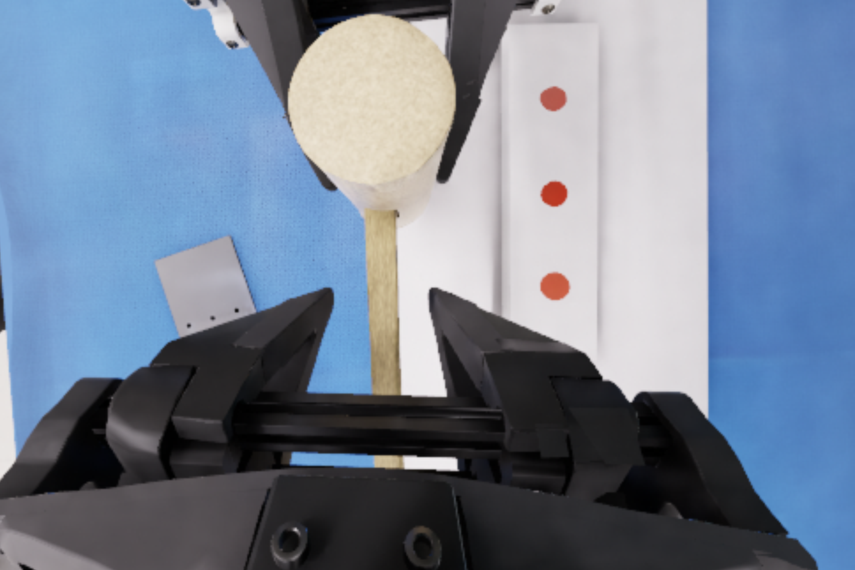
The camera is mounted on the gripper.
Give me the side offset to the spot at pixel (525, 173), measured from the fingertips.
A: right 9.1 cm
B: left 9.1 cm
A
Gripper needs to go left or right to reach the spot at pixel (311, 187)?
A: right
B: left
B
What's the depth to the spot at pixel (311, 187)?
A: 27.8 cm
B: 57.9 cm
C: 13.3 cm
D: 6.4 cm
A
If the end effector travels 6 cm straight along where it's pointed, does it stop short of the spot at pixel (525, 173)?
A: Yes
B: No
A
